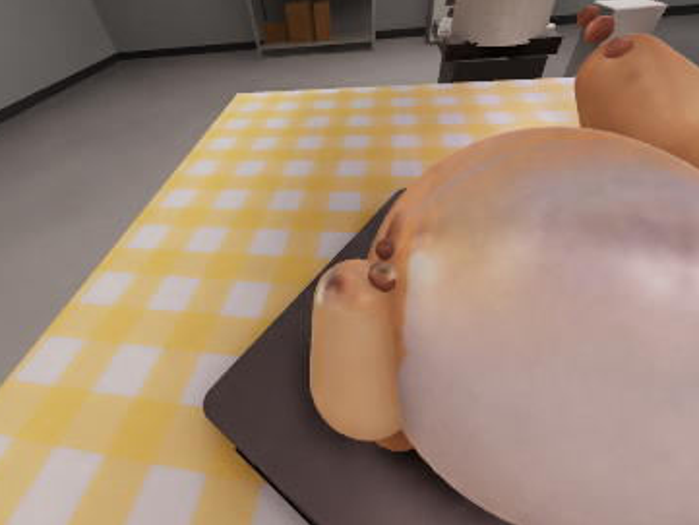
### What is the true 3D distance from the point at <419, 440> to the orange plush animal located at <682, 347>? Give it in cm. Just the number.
6.0

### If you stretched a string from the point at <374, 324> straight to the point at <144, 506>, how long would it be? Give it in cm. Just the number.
14.0

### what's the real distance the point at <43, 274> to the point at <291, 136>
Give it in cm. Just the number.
151.8

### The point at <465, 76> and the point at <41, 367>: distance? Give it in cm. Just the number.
64.3

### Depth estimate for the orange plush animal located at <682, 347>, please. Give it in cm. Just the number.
5.7

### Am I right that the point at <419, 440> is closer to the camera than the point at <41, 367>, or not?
yes

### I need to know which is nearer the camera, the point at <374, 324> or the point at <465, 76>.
point at <374, 324>

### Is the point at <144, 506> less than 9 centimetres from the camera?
no

